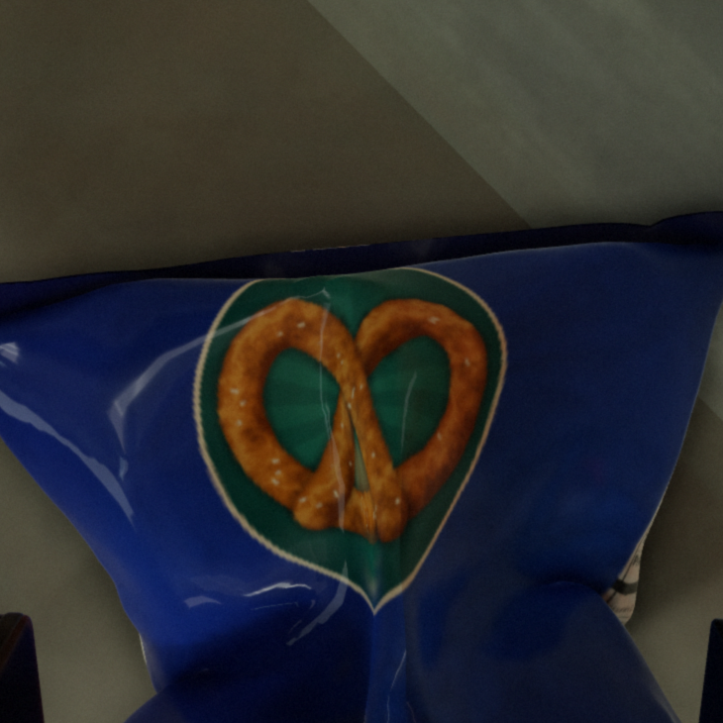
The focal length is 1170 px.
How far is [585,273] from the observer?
185 millimetres

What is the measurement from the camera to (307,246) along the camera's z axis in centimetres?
22.1

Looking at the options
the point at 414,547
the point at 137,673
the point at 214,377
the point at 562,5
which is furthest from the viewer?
the point at 137,673

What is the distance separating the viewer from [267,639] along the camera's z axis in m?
0.191

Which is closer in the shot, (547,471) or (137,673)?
(547,471)

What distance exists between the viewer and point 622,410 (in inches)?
7.36

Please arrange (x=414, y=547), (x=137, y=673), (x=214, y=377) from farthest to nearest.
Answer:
(x=137, y=673) > (x=214, y=377) > (x=414, y=547)

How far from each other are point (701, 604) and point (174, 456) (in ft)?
0.360

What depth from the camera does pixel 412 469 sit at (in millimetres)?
159

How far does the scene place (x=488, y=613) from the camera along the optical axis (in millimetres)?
180

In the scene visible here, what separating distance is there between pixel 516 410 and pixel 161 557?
61 millimetres

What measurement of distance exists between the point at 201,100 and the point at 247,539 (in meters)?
0.085

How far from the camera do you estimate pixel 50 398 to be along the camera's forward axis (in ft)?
0.625

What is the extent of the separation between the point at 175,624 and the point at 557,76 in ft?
0.381

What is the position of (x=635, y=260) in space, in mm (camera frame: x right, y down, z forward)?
(44, -16, 189)

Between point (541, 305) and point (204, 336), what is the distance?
0.052m

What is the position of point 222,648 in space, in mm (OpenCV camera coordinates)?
(-23, 48, 193)

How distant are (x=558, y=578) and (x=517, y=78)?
0.090m

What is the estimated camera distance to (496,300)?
0.578 ft

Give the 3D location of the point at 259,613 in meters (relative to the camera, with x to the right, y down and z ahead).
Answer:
(-0.016, 0.040, 0.187)

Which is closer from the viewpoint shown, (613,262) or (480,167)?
(613,262)

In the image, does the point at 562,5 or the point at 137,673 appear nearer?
the point at 562,5

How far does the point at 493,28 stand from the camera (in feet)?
0.690
